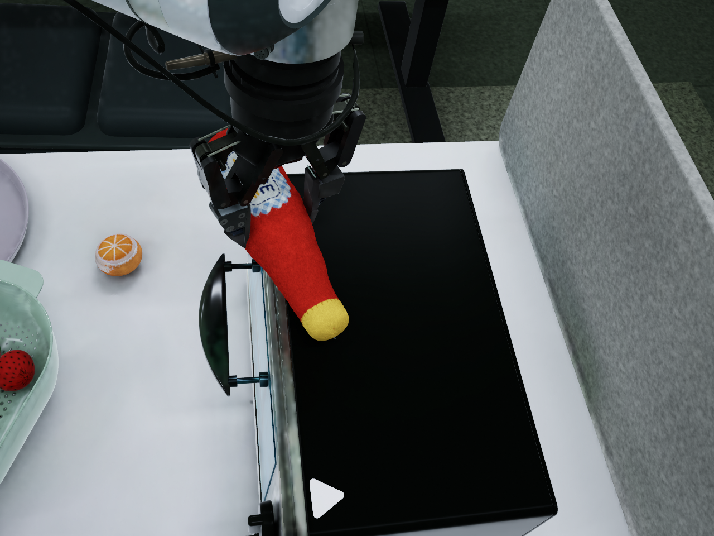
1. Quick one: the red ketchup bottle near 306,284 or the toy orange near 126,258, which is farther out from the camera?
The toy orange
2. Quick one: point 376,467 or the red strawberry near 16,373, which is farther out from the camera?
The red strawberry near 16,373
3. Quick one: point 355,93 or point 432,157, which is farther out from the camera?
Point 432,157
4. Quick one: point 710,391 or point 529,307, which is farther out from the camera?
Point 529,307
